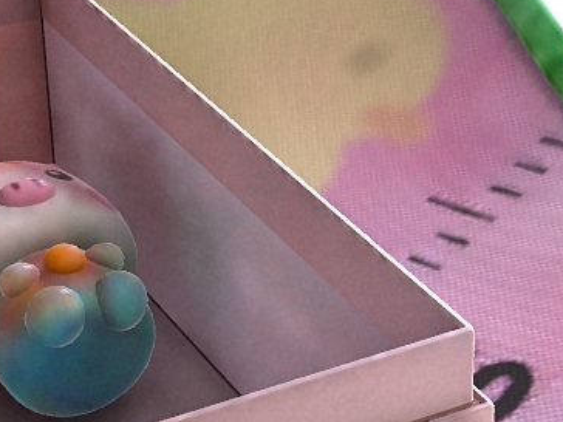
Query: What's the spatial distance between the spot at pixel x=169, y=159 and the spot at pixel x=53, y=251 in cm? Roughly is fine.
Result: roughly 4 cm
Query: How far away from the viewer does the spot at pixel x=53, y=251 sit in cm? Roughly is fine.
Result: roughly 41 cm
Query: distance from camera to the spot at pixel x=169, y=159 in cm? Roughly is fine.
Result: roughly 44 cm
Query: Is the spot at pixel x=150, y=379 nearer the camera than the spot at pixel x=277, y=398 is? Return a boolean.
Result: false
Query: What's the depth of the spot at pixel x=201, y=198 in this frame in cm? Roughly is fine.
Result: roughly 43 cm
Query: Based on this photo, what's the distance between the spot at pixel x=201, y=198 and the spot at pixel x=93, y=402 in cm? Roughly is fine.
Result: roughly 5 cm
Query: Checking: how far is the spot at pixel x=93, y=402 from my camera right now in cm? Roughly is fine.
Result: roughly 42 cm
